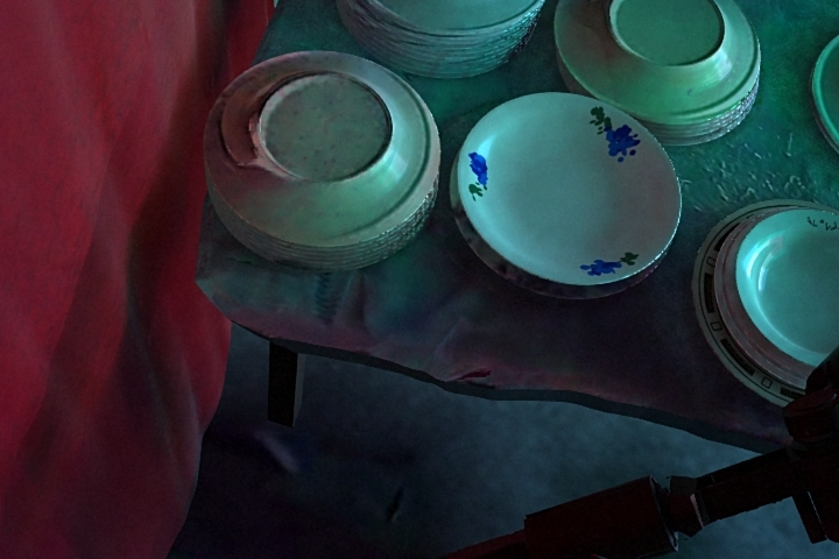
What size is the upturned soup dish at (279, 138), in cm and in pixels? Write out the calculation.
Actual size ≈ 24.2 cm
Edge pixels: (202, 148), (440, 148)
Apparent size = 440 - 202 = 238 px
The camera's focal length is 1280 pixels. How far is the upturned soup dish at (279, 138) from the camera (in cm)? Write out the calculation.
Distance from the camera = focal length × actual size / apparent size = 1280 × 24.2 / 238 = 130.2 cm
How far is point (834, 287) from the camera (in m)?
1.340
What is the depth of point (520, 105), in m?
1.376
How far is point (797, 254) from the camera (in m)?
1.349
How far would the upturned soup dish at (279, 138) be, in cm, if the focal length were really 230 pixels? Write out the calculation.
Distance from the camera = focal length × actual size / apparent size = 230 × 24.2 / 238 = 23.4 cm
